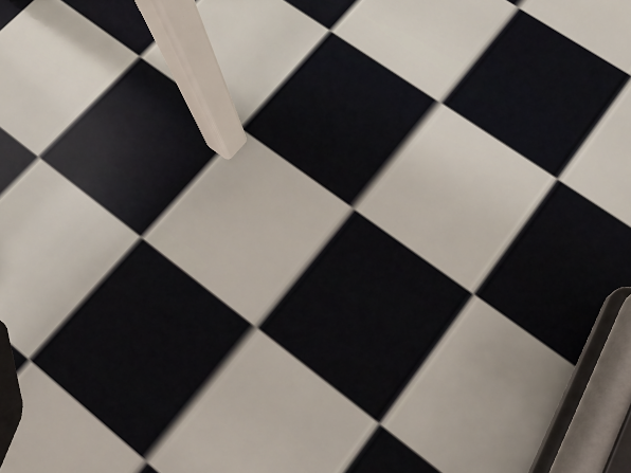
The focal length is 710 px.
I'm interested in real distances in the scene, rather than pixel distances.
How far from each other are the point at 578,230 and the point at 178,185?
60.4 centimetres

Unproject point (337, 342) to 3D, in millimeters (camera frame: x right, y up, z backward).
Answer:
(31, -148, -1004)

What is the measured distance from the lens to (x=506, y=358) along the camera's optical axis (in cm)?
97.7

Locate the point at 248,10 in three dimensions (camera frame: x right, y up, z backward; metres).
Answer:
(-0.111, 0.378, -1.193)

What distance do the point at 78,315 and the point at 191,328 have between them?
6.38 inches

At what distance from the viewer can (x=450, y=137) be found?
3.579 ft

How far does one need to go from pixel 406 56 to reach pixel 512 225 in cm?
33.0

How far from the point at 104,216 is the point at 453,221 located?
1.709 feet

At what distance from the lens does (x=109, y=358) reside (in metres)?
1.02

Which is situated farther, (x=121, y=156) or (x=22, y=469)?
(x=121, y=156)

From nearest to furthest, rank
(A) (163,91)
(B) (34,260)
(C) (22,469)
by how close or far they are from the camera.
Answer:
(C) (22,469) → (B) (34,260) → (A) (163,91)

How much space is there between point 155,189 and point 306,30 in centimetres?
35.9

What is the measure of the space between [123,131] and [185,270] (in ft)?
0.83

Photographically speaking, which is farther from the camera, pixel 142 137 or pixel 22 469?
pixel 142 137

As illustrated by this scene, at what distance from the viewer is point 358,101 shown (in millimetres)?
1123

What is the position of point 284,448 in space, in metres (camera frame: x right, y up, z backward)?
(-0.040, -0.282, -0.965)

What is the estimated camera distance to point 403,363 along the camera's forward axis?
3.237ft

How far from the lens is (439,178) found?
1070 millimetres

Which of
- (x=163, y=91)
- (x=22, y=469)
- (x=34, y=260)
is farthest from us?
(x=163, y=91)

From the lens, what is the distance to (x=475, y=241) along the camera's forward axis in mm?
1034

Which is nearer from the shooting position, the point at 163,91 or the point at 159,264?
the point at 159,264

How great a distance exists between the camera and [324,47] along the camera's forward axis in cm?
115.9

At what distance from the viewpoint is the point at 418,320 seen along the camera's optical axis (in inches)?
39.54
